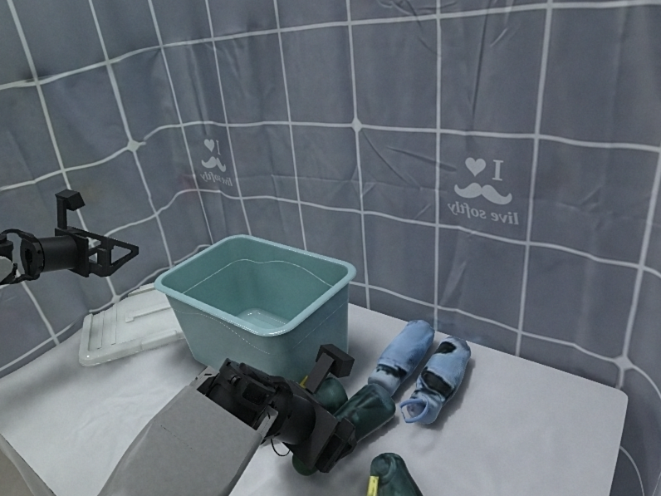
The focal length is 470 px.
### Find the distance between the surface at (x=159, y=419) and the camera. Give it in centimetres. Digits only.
39.4

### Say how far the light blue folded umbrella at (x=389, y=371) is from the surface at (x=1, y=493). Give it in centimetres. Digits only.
155.9

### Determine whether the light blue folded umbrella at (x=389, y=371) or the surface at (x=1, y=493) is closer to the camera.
light blue folded umbrella at (x=389, y=371)

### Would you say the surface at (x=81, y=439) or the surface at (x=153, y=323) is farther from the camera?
surface at (x=153, y=323)

